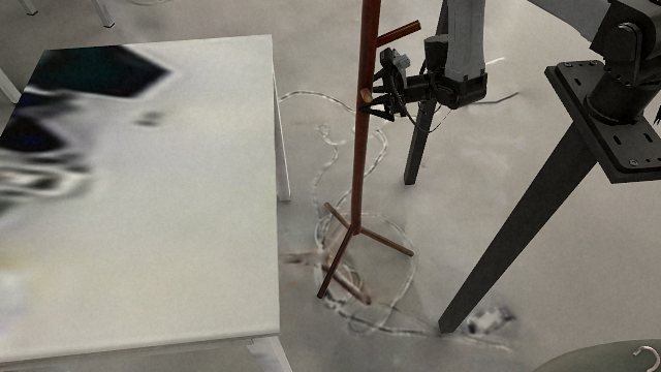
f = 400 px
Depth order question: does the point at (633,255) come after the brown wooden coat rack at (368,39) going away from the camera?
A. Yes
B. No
A. Yes
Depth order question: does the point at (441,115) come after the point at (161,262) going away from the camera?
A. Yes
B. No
A. Yes
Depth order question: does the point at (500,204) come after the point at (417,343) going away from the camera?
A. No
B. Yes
B. Yes
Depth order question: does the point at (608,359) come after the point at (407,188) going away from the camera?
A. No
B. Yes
A. No
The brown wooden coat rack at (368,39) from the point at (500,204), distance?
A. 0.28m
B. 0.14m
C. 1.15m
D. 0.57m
C. 1.15m
